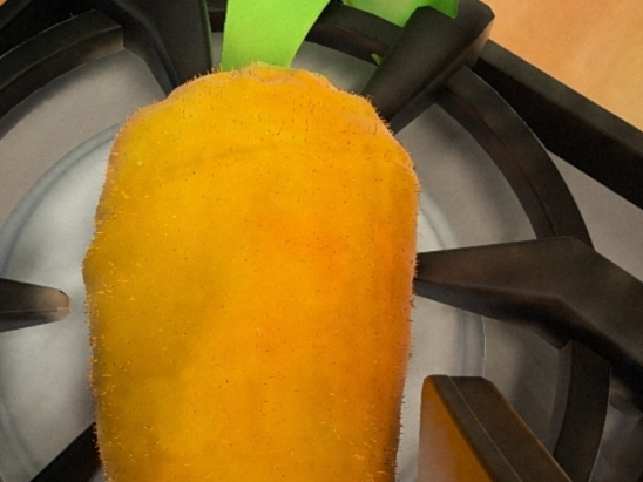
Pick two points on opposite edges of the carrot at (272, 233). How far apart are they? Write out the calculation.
Actual size ≈ 3.8 cm
Endpoints: (95, 215), (416, 248)
Apparent size = √((416 - 95)² + (248 - 215)²) = 323 px
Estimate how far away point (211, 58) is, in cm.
13.7
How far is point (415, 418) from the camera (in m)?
0.127
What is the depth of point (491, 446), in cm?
7.2
